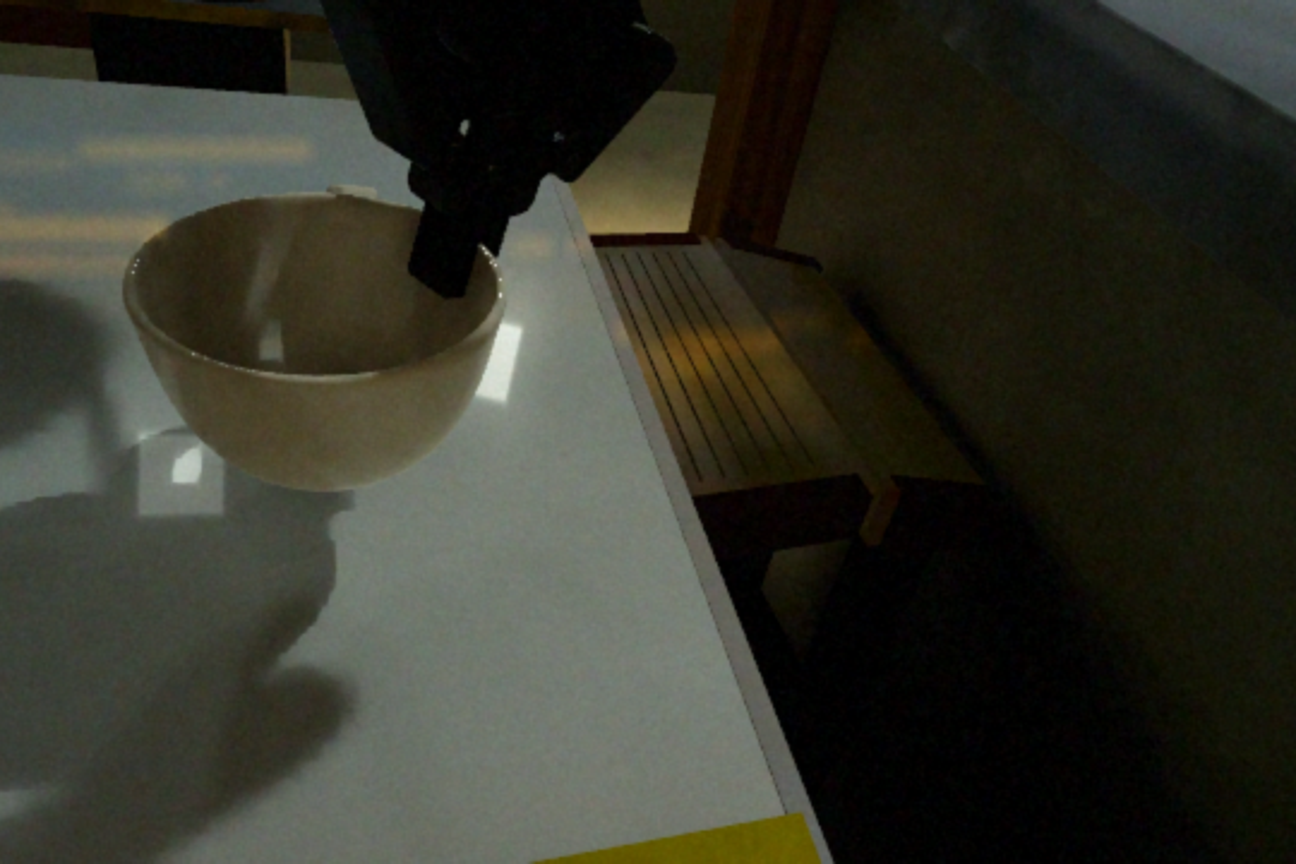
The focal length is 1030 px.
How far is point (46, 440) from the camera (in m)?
0.373
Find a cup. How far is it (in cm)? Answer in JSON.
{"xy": [320, 284], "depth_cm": 35.3}
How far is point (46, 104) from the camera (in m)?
0.572
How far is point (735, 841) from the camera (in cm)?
29.8
